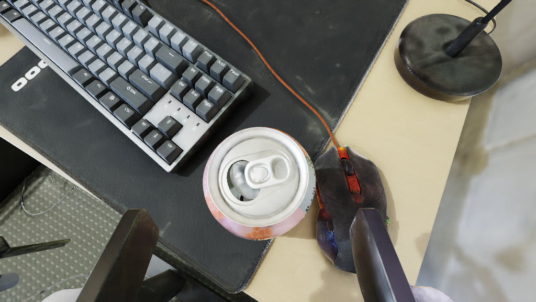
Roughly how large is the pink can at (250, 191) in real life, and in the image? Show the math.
Actual span ≈ 6.1 cm
Opposite edges: (219, 223), (299, 143)
Apparent span = √((299 - 219)² + (223 - 143)²) = 113 px
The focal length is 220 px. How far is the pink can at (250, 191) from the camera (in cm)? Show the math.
Distance from the camera = focal length × actual span / apparent span = 220 × 6.1 / 113 = 11.9 cm
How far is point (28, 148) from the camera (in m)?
0.251
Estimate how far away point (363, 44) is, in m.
0.290
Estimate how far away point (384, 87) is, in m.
0.275
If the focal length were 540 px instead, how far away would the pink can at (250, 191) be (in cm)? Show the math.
Distance from the camera = focal length × actual span / apparent span = 540 × 6.1 / 113 = 29.2 cm
